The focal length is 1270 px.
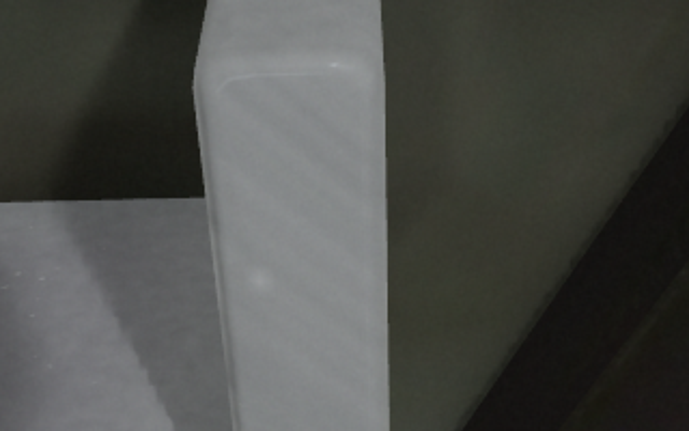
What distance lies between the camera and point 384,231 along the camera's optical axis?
129mm

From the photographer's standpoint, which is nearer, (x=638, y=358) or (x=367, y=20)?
(x=367, y=20)

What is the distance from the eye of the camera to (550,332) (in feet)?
0.782

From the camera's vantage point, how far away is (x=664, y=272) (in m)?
0.205

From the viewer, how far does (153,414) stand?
183 mm

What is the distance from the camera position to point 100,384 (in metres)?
0.189

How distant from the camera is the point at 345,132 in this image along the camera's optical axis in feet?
0.396

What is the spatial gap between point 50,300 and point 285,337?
3.19 inches

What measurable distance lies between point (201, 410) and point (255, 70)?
79 millimetres

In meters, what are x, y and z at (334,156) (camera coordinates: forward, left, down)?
(0.122, 0.001, -0.006)

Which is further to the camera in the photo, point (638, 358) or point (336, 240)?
point (638, 358)

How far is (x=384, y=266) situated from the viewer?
0.433 feet

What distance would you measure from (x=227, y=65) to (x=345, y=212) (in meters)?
0.019

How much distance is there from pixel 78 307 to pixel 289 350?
7.7cm

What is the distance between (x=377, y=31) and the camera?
124 millimetres

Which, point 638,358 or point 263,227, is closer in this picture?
point 263,227

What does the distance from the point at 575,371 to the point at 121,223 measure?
8.4 cm

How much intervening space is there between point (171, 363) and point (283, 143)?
0.260ft

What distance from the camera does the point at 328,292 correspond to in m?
0.132

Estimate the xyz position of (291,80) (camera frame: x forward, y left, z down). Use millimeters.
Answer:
(117, 5, -12)

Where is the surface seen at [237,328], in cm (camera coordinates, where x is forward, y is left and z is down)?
(13.5, 1.1, 1.2)
